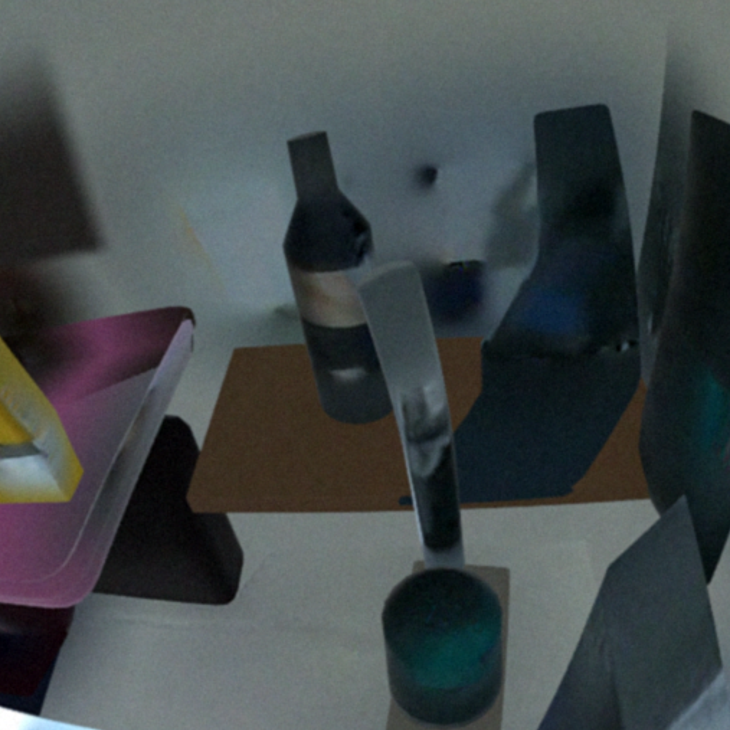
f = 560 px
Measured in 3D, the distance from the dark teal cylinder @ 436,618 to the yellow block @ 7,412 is 28.7 centimetres.
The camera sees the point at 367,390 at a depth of 44.3 centimetres.
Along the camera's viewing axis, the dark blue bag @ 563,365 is 44.3 centimetres out.
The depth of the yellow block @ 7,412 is 30.4 centimetres.
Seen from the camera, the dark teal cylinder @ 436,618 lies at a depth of 16.9 centimetres.
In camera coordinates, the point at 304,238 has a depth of 37.3 centimetres.
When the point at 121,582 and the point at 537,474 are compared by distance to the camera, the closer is the point at 537,474.
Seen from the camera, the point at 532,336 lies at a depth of 42.6 centimetres.
